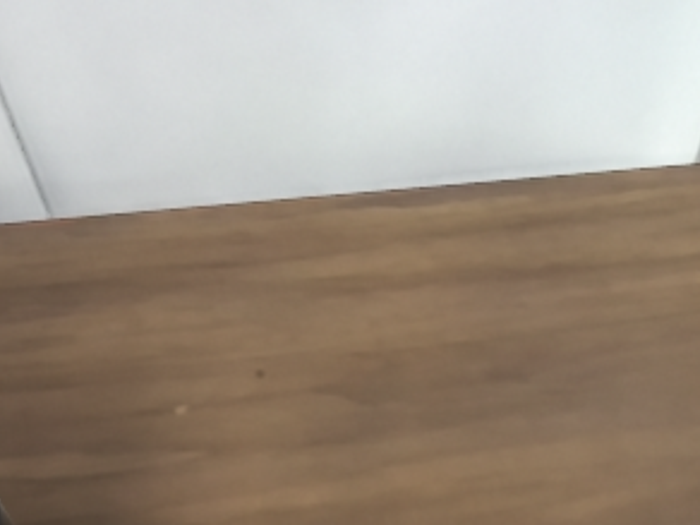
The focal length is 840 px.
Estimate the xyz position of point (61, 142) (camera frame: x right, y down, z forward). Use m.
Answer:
(-0.167, -0.069, 0.502)

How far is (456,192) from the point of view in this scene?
1.541 ft

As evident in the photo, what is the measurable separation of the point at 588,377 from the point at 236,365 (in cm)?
15.9

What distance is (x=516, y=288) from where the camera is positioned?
0.410 meters

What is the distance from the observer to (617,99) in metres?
0.465

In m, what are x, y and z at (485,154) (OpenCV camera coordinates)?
(0.080, -0.063, 0.493)

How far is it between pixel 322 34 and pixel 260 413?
0.673 ft

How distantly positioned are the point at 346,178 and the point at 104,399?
0.206 meters

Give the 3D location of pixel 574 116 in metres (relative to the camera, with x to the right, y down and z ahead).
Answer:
(0.127, -0.082, 0.473)

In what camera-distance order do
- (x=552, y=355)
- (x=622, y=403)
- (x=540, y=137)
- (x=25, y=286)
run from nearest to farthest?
(x=622, y=403) < (x=552, y=355) < (x=25, y=286) < (x=540, y=137)

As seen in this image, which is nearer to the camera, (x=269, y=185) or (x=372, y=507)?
(x=372, y=507)

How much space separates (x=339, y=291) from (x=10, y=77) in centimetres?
22.1

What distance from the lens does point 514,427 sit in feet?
1.138

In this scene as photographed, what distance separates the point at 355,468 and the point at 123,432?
4.00 inches

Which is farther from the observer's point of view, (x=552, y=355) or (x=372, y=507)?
(x=552, y=355)

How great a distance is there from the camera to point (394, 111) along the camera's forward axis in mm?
476

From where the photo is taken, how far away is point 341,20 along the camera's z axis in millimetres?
442

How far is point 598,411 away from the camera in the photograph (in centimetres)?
35.1

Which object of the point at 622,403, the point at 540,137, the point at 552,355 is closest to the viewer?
the point at 622,403

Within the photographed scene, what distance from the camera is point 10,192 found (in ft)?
1.726

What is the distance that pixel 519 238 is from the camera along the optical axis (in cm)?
43.8

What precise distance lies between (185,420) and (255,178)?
0.194 m
